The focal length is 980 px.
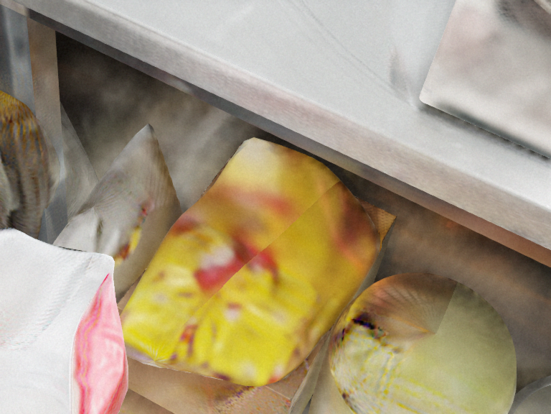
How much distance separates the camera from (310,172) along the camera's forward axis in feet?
3.946

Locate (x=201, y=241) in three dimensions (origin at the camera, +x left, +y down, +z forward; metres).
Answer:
(0.084, 0.039, 1.117)

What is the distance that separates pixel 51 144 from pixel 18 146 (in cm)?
3.8

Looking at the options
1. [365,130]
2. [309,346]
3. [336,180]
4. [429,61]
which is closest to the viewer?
[365,130]

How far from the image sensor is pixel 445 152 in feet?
2.331

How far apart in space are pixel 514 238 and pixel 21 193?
1.810 feet

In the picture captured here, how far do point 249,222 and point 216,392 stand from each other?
0.680 feet

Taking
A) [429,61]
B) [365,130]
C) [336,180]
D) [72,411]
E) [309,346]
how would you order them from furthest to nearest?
[336,180]
[309,346]
[429,61]
[365,130]
[72,411]

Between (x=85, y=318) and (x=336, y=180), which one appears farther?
(x=336, y=180)

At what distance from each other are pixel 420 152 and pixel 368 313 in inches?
17.36

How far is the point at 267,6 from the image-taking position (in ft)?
2.572

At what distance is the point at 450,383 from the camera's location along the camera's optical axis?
106.6cm

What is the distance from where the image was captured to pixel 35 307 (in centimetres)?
82.2

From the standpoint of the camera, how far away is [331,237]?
1175 mm

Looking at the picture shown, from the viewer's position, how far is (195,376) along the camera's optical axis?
116.4 centimetres

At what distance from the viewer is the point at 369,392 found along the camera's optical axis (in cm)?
106.6

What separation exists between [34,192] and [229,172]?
24.8 cm

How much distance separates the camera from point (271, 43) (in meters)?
0.758

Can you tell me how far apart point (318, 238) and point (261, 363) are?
0.169 m

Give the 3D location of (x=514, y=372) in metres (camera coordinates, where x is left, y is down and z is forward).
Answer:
(-0.270, 0.187, 1.105)

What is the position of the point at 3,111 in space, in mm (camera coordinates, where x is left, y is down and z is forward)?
(270, -95, 966)

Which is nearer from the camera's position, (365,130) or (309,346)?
(365,130)

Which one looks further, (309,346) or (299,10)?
(309,346)
